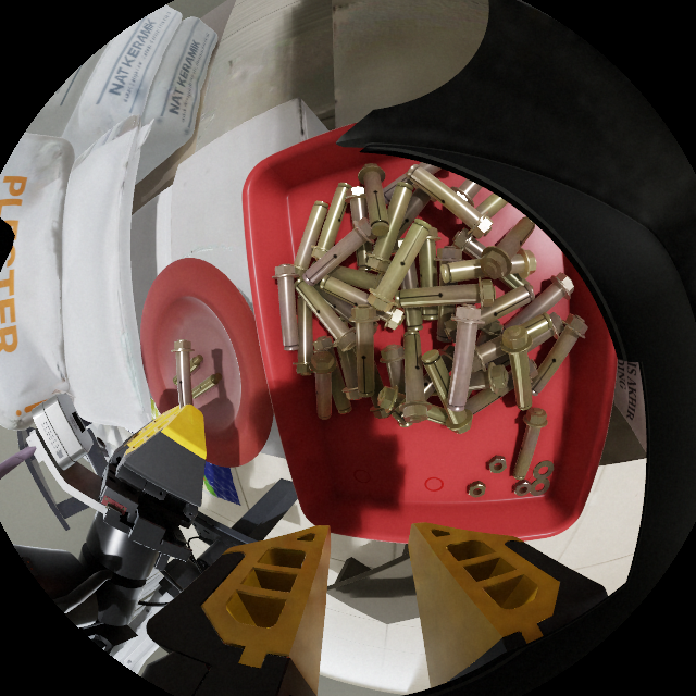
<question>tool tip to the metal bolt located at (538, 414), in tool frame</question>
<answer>12.0 cm to the right, then 1.3 cm up, then 6.7 cm forward</answer>
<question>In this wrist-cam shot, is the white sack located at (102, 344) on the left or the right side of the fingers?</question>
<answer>left</answer>
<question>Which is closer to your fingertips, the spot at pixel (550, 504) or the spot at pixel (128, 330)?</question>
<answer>the spot at pixel (550, 504)</answer>
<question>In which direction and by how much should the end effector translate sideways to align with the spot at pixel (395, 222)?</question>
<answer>2.1 cm to the right</answer>
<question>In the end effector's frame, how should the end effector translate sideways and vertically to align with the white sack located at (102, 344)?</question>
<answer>29.0 cm to the left, then 5.1 cm up</answer>
